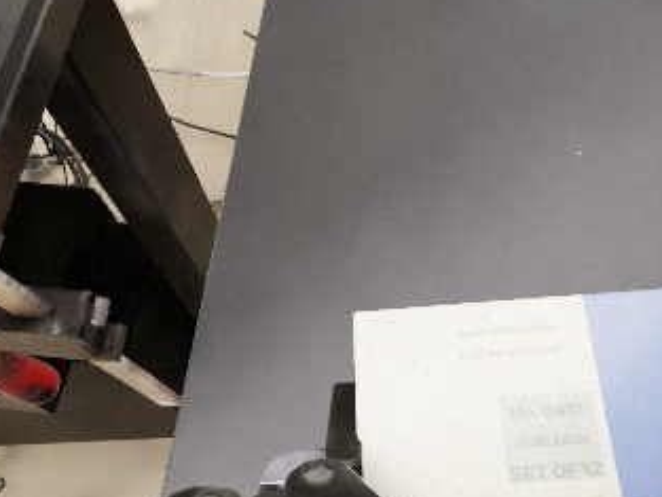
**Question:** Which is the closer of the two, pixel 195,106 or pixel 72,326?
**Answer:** Pixel 72,326 sits closer.

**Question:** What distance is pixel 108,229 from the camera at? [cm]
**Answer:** Maybe 83.3 cm.

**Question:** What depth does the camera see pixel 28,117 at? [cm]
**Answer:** Roughly 31.5 cm from the viewpoint.

